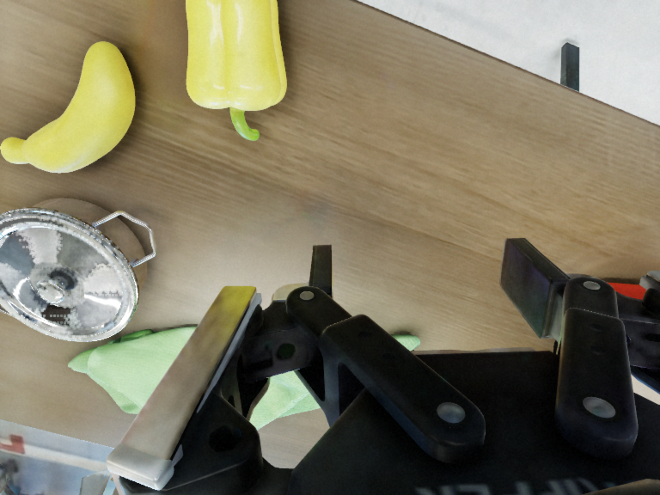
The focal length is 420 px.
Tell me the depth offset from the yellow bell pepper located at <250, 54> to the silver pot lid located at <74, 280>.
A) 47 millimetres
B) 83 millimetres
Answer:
B
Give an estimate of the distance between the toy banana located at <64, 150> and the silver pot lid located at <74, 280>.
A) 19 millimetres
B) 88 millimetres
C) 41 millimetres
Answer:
B
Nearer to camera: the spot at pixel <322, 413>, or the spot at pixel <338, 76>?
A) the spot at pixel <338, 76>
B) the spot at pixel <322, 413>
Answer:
A
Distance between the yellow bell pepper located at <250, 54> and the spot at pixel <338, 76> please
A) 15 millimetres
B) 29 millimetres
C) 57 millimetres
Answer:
C
